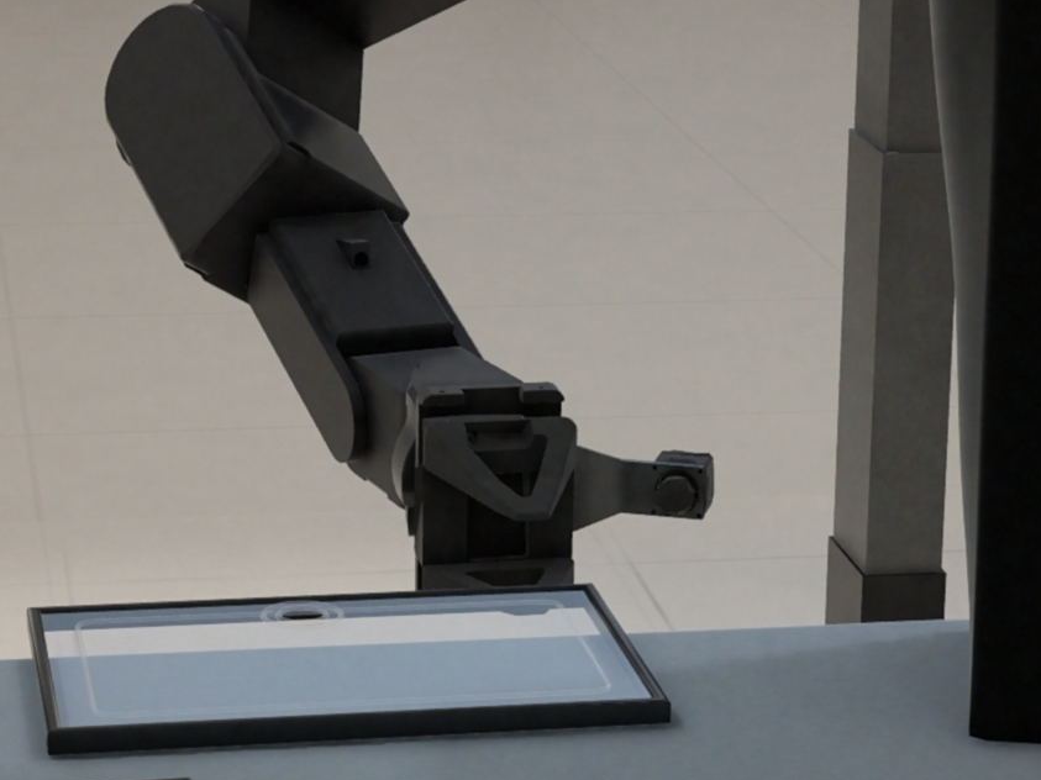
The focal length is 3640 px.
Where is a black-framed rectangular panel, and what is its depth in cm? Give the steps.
Position in the image: (194, 679)
Opposite edges: (35, 681), (637, 650)
Apparent size = sqrt((637 - 35)^2 + (681 - 650)^2) = 603 px
True size ≈ 23.7 cm
Depth = focal length * true size / apparent size = 3640 * 23.7 / 603 = 143.1 cm
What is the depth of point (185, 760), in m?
1.346
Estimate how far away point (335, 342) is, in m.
1.755
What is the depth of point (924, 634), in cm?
150.7
